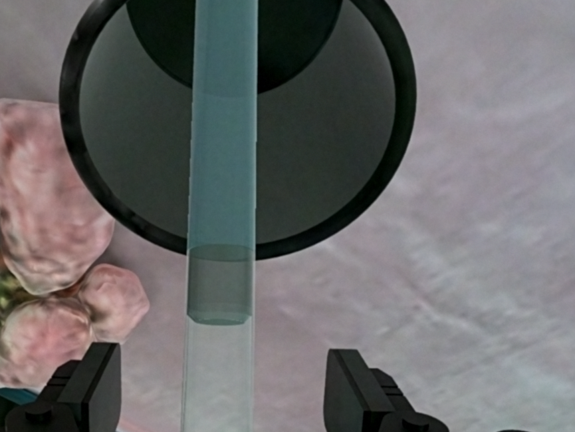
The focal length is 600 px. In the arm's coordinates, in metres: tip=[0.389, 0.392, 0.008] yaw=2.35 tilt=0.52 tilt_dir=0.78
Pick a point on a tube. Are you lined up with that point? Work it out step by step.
Tube: pixel (214, 200)
Going straight down, the gripper lands at: (223, 323)
Offset right in the image ≈ -0.004 m
Offset up in the image ≈ 0.029 m
Image right, in the arm's axes = (cos(yaw), sin(yaw)) = (cos(2.35), sin(2.35)) = (-0.703, 0.711)
Image up, in the arm's axes = (-sin(yaw), cos(yaw)) = (-0.711, -0.703)
Move = offset right * image right + offset up * image up = -0.004 * (-0.703, 0.711) + 0.029 * (-0.711, -0.703) = (-0.018, -0.023) m
Target = tip + move = (0.389, 0.392) + (-0.018, -0.023) = (0.371, 0.369) m
Distance to move = sqrt((-0.018)^2 + (-0.023)^2) = 0.029 m
Lined up (within 0.02 m)? 0.029 >= 0.02, so no
